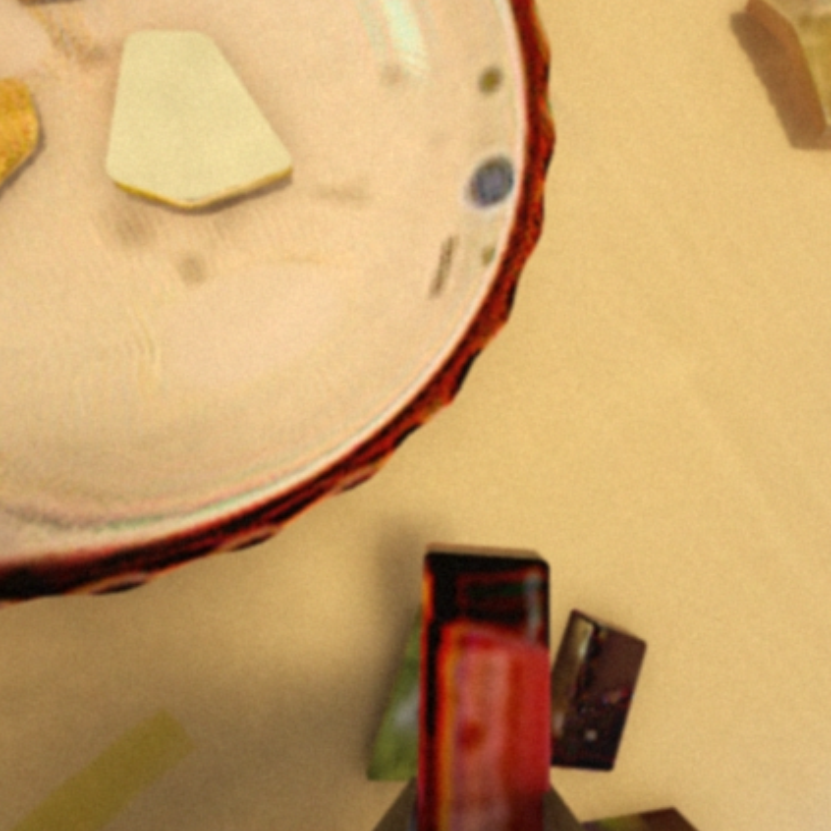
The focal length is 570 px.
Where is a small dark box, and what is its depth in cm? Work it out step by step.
Location: (588, 641)
Edge pixels: (569, 769), (609, 623)
Apparent span = sqrt((609 - 569)**2 + (769 - 623)**2) = 151 px
Real span ~ 4.7 cm
Depth = focal length * real span / apparent span = 570 * 4.7 / 151 = 17.7 cm
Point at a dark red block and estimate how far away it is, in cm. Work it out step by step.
Location: (480, 637)
Edge pixels: (418, 753), (550, 753)
Apparent span = 550 - 418 = 132 px
Real span ~ 2.3 cm
Depth = focal length * real span / apparent span = 570 * 2.3 / 132 = 9.9 cm
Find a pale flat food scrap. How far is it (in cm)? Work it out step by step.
Location: (226, 146)
Edge pixels: (199, 33), (199, 205)
Apparent span = 205 - 33 = 172 px
Real span ~ 4.3 cm
Depth = focal length * real span / apparent span = 570 * 4.3 / 172 = 14.2 cm
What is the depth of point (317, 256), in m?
0.157
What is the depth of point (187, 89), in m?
0.140
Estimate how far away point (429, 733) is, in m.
0.098
